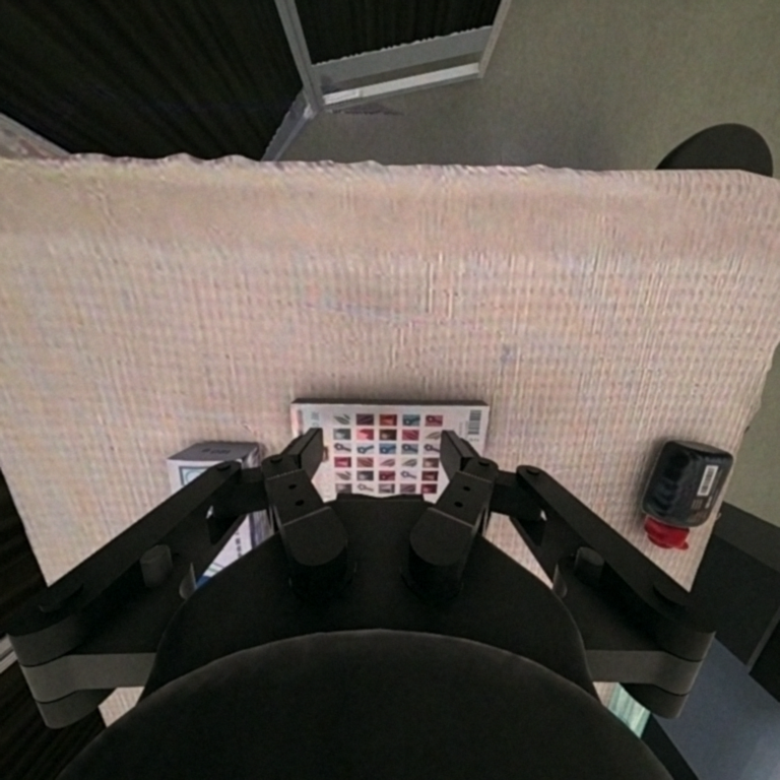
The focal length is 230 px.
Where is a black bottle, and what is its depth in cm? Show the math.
Pixel: (681, 474)
Endpoints: (670, 525), (702, 442)
Apparent span = √((702 − 670)² + (525 − 442)²) = 89 px
Real span ≈ 8.2 cm
Depth = focal length × real span ÷ apparent span = 230 × 8.2 ÷ 89 = 21.2 cm
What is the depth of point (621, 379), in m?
0.209
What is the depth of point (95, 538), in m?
0.232
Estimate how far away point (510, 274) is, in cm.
18.8
